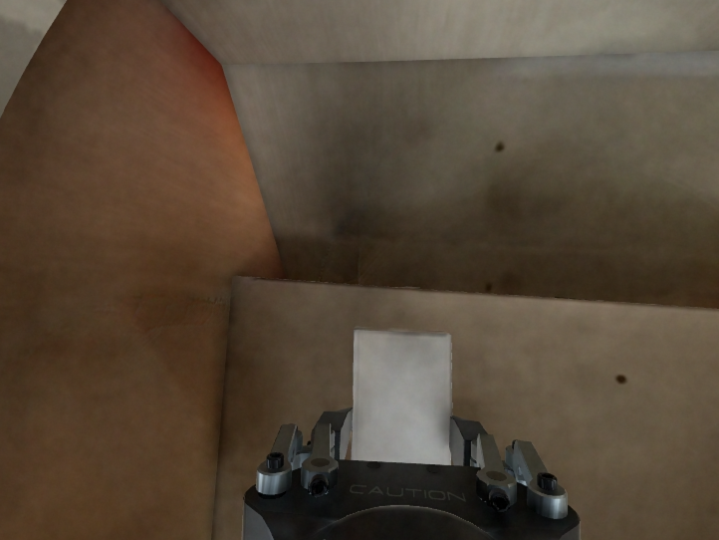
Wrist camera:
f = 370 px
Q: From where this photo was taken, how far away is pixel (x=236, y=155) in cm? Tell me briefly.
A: The depth of pixel (x=236, y=155) is 38.1 cm.
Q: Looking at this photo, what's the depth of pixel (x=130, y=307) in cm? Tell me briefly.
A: The estimated depth of pixel (x=130, y=307) from the camera is 25.9 cm.
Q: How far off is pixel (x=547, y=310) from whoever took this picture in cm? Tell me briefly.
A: Measured from the camera, pixel (x=547, y=310) is 33.2 cm away.
